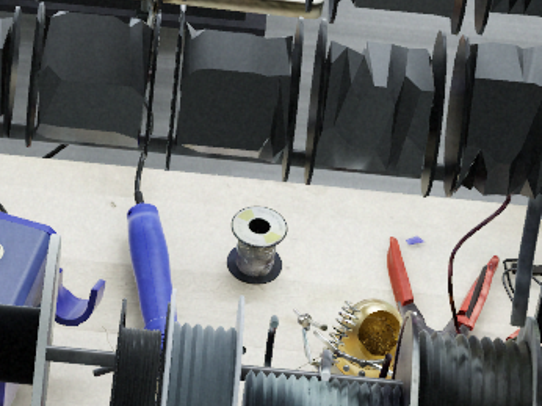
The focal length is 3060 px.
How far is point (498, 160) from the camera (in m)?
2.076
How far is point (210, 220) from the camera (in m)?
3.075
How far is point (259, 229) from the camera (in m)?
3.014
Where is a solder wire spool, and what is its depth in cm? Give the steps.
Location: (262, 259)
Edges: (250, 283), (262, 207)
Size in pixels = √((262 - 250)² + (283 - 207)²) = 77 px
Physical size ≈ 7.6 cm
Depth = focal length · physical size / size in pixels = 3060 · 7.6 / 77 = 302.0 cm
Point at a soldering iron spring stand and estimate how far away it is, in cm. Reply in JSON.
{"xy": [375, 364], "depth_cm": 283.9}
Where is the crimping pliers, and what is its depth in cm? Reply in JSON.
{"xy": [489, 270], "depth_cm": 301.0}
